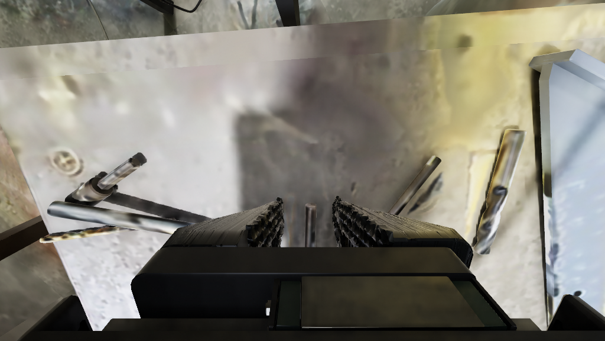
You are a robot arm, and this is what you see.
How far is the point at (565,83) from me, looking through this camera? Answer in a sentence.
The image puts the point at (565,83) at a depth of 109 mm.
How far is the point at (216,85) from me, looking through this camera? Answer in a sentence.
The image puts the point at (216,85) at a depth of 122 mm.
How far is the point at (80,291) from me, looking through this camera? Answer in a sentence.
The image puts the point at (80,291) at a depth of 165 mm.
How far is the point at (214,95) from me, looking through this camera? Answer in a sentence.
The image puts the point at (214,95) at a depth of 124 mm.
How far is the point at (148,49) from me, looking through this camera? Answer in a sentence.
The image puts the point at (148,49) at a depth of 118 mm.
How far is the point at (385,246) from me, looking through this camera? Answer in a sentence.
The image puts the point at (385,246) at a depth of 60 mm.
